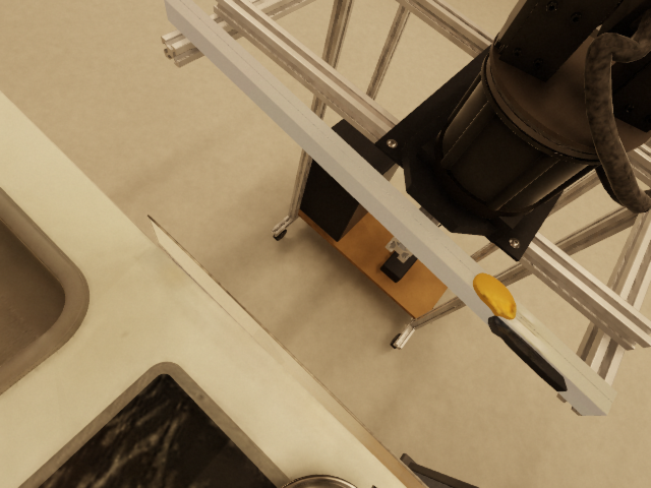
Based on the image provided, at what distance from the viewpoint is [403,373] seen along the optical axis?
94.9cm

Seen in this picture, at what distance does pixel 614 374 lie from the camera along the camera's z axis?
0.264 m

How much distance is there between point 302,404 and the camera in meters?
0.243

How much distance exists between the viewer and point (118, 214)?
273 millimetres

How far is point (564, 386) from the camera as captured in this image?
0.233m

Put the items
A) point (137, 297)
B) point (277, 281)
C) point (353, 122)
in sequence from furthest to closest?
point (277, 281) > point (353, 122) > point (137, 297)

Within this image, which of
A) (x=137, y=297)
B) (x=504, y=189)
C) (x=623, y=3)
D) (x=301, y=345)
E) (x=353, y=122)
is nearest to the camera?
(x=623, y=3)

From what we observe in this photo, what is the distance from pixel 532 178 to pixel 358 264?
0.758 meters

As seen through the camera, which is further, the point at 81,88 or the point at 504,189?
the point at 81,88

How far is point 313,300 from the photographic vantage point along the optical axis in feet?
3.230

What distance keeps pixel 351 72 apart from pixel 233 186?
0.706 m

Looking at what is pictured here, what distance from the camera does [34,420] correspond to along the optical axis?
0.691ft

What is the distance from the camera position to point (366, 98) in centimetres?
30.6

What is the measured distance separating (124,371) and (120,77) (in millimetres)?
1254

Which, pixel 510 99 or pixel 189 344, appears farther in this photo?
pixel 189 344

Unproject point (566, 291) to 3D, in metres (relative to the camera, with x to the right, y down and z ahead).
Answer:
(0.188, 0.037, 0.279)

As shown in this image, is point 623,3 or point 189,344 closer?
point 623,3

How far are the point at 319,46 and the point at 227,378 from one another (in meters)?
1.486

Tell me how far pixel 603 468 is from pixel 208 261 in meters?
1.193

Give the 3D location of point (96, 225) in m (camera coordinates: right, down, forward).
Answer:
(-0.171, -0.014, 0.266)

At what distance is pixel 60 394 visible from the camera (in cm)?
21.8

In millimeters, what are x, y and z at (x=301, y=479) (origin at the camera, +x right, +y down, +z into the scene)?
(-14, 142, 215)

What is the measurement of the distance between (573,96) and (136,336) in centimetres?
30.0
